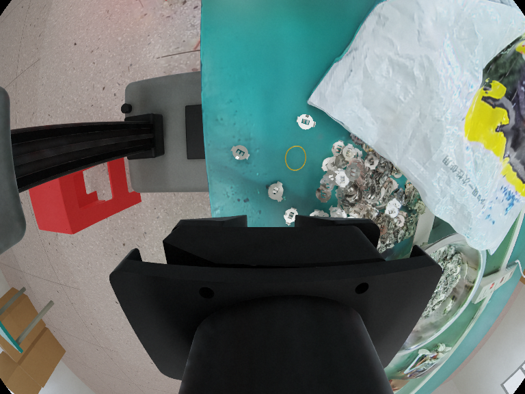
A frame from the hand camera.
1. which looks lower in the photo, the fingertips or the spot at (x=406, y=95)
The fingertips are lower in the photo.
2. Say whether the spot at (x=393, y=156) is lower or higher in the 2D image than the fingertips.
In the 2D image, the spot at (x=393, y=156) appears higher than the fingertips.
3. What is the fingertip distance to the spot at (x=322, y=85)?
Close to 16.2 centimetres.
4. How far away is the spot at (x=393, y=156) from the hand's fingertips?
The fingertips are 14.9 centimetres from the spot at (x=393, y=156).
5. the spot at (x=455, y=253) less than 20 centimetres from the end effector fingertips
Nope.
